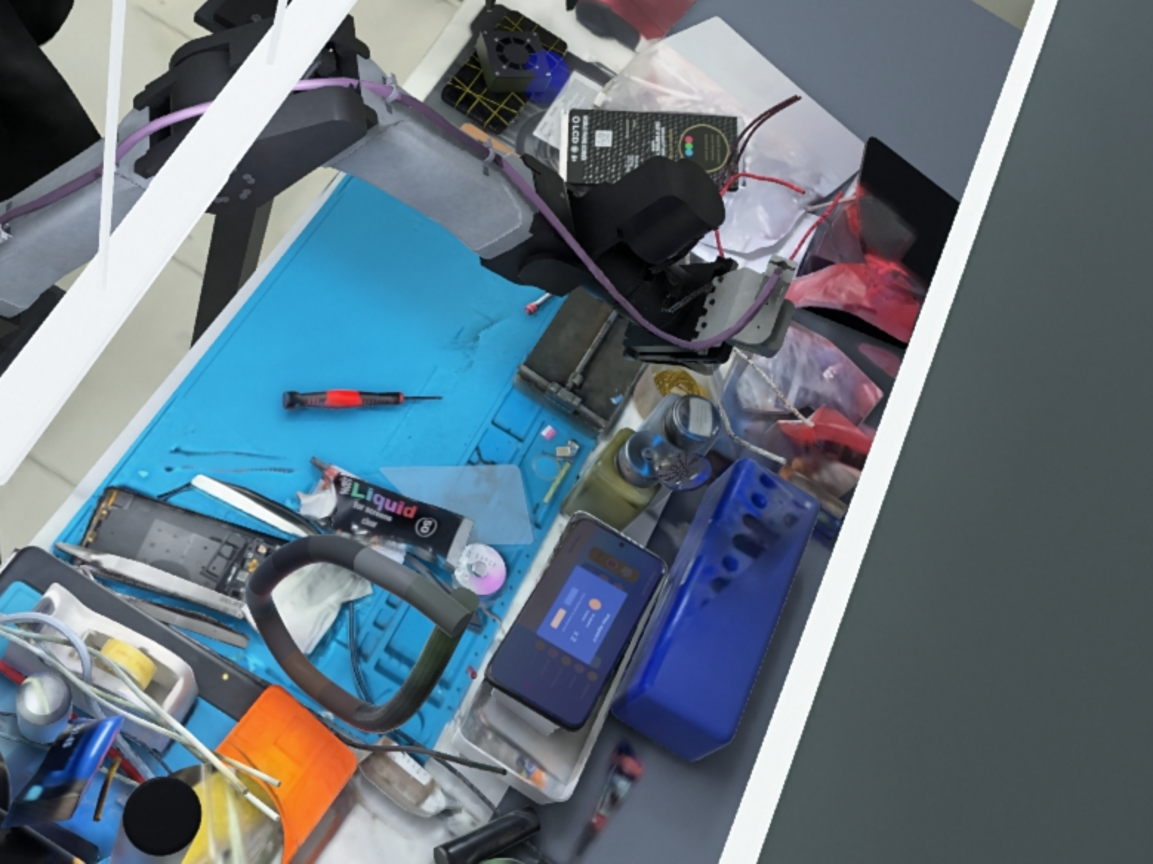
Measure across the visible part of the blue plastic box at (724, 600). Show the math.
True size ≈ 25.0 cm
Edges: (662, 745), (779, 476)
Size in pixels = √((779 − 662)² + (745 − 476)²) = 293 px
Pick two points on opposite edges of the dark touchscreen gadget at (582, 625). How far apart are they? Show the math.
True size ≈ 8.4 cm
Edges: (530, 594), (623, 650)
Size in pixels = √((623 − 530)² + (650 − 594)²) = 109 px
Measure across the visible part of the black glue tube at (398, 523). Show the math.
True size ≈ 11.1 cm
Edges: (336, 504), (466, 545)
Size in pixels = √((466 − 336)² + (545 − 504)²) = 136 px
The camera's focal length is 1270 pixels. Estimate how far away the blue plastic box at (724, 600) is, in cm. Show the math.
Depth = focal length × true size ÷ size in pixels = 1270 × 25.0 ÷ 293 = 108.4 cm
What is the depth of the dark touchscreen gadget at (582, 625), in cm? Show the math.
Depth = focal length × true size ÷ size in pixels = 1270 × 8.4 ÷ 109 = 97.9 cm
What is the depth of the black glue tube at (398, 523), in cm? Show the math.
Depth = focal length × true size ÷ size in pixels = 1270 × 11.1 ÷ 136 = 103.7 cm
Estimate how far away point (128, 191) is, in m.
0.796
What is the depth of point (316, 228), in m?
1.169
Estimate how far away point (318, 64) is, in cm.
75.5
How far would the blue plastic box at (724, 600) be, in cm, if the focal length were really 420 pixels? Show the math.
Depth = focal length × true size ÷ size in pixels = 420 × 25.0 ÷ 293 = 35.8 cm
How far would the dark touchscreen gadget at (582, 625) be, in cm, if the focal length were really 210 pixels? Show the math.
Depth = focal length × true size ÷ size in pixels = 210 × 8.4 ÷ 109 = 16.2 cm
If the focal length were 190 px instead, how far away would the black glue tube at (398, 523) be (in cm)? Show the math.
Depth = focal length × true size ÷ size in pixels = 190 × 11.1 ÷ 136 = 15.5 cm
